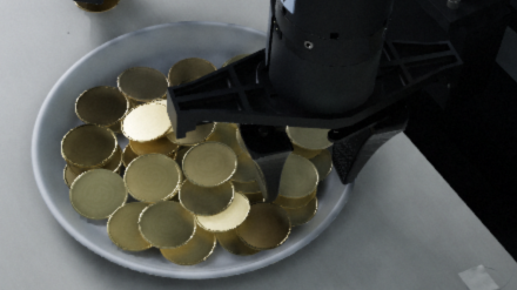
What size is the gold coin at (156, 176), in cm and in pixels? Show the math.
Physical size ≈ 3.3 cm
Edges: (124, 184), (179, 171)
Size in the image = √((179 - 124)² + (184 - 171)²) = 57 px
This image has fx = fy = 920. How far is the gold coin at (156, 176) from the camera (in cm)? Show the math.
Distance from the camera = focal length × physical size / size in the image = 920 × 3.3 / 57 = 53.3 cm
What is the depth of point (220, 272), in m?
0.52
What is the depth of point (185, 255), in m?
0.54
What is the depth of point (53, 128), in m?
0.57
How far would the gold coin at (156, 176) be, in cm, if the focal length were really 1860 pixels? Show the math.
Distance from the camera = focal length × physical size / size in the image = 1860 × 3.3 / 57 = 107.7 cm
